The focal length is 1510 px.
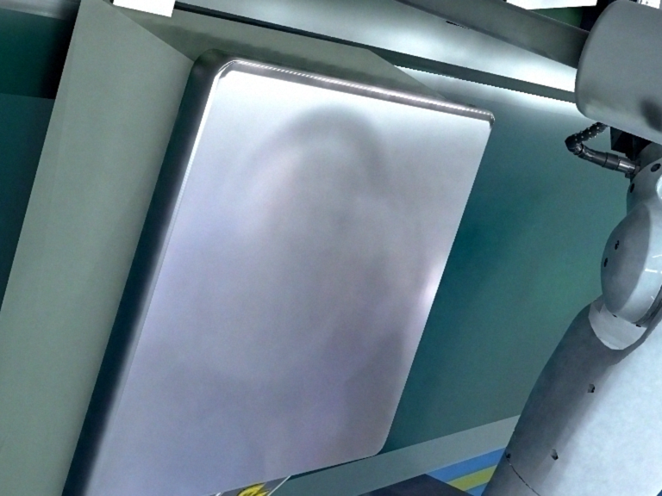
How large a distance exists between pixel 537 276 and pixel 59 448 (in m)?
0.735

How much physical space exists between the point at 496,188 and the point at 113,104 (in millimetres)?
578

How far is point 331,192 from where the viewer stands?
2.514 ft

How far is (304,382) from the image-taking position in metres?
0.815

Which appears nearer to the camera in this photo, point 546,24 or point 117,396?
point 546,24

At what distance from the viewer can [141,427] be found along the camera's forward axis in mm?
696

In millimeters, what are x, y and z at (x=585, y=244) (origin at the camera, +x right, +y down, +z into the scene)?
(243, -3, 1441)

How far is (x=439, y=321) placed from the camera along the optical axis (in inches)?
47.31

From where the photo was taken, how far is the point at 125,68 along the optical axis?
2.228 feet

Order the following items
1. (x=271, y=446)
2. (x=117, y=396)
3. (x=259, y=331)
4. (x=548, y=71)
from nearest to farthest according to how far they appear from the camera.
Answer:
(x=117, y=396) → (x=259, y=331) → (x=271, y=446) → (x=548, y=71)

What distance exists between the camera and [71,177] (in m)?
0.694

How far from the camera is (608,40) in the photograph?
0.578 m

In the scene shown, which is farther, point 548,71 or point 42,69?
point 548,71

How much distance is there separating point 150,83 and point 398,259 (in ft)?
0.768

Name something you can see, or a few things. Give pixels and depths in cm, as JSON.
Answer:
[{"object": "flat rectangular box", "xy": [188, 349], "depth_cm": 70.5}]

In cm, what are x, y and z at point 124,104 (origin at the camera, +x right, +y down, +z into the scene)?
(-9.3, -6.4, 67.9)

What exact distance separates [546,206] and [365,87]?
59.3 centimetres

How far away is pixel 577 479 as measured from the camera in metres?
0.899
